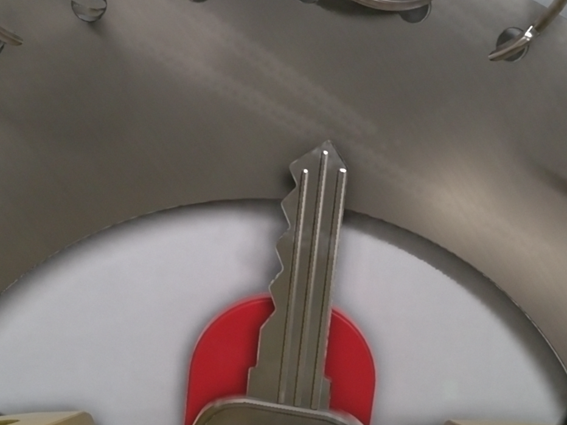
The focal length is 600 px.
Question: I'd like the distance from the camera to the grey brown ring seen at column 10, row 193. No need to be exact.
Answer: 6 cm

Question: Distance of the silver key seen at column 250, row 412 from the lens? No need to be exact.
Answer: 7 cm

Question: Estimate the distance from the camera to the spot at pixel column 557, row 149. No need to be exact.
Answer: 7 cm

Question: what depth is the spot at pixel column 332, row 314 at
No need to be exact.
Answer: 7 cm

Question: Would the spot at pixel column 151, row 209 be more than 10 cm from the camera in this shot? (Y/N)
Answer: N

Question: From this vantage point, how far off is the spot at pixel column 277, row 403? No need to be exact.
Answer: 7 cm

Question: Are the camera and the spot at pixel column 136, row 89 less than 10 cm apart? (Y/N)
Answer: Y

